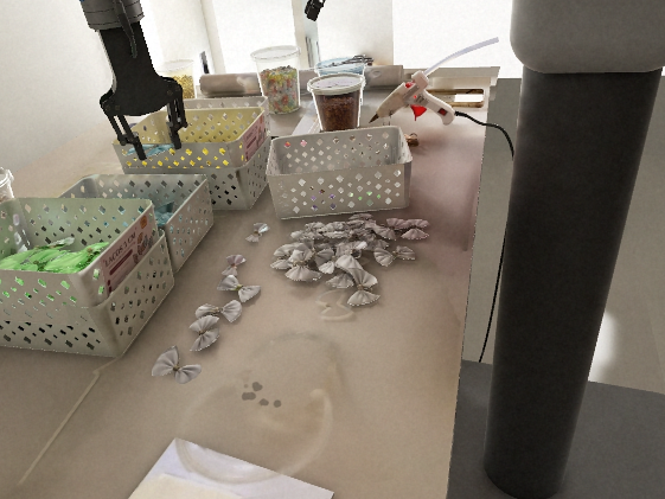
<question>What's the front-to-back distance from the white bow located at <250, 292> to the white basket located at <337, 184>, relative to the camera (inches)? Return JSON.</question>
<answer>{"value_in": 4.1}</answer>
<question>Along the viewing direction, how far away is the surface at <308, 72> (inches)? Return JSON.</question>
<answer>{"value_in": 44.6}</answer>
<question>The surface at <202, 179> and the surface at <605, 31>: which one is nearer to the camera? Return JSON.</question>
<answer>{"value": "surface at <605, 31>"}</answer>
